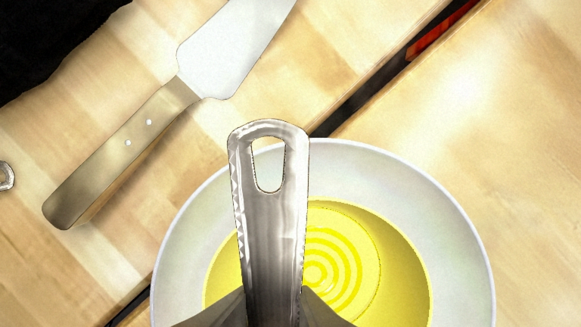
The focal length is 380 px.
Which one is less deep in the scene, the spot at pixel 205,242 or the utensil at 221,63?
The spot at pixel 205,242 is nearer.
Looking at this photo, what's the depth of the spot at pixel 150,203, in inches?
The spot at pixel 150,203 sits about 10.6 inches away.
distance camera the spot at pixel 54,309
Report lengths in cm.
Approximately 27.5 centimeters.
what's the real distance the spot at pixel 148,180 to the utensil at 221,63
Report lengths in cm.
Roughly 9.7 centimeters.
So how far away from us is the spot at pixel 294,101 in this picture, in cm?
26.4 centimeters from the camera.
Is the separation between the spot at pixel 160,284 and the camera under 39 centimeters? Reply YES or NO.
YES
